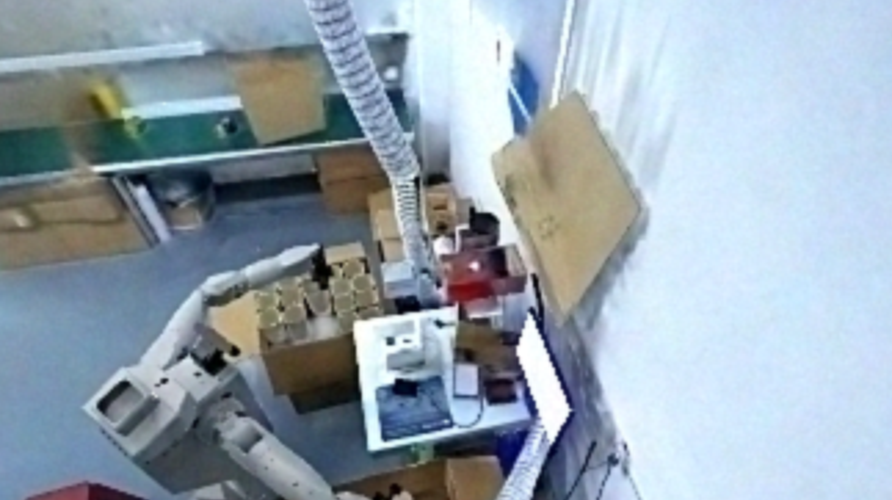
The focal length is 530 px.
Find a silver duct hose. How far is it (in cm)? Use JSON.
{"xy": [341, 23], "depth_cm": 137.4}
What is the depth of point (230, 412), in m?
1.657
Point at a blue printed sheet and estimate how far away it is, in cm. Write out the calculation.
Location: (412, 424)
Opposite edges: (378, 415), (447, 401)
Span in pixels = √((447 − 378)² + (415 − 401)²) = 70 px
Real span ≈ 28.4 cm
Depth = focal length × real span / span in pixels = 530 × 28.4 / 70 = 215.0 cm
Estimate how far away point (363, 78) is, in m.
1.492
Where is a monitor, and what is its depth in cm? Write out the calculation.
Location: (542, 363)
Opposite edges: (524, 322), (564, 430)
Span in pixels = √((564 − 524)² + (430 − 322)²) = 115 px
Real span ≈ 42.8 cm
Depth = focal length × real span / span in pixels = 530 × 42.8 / 115 = 197.3 cm
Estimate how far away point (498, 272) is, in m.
1.915
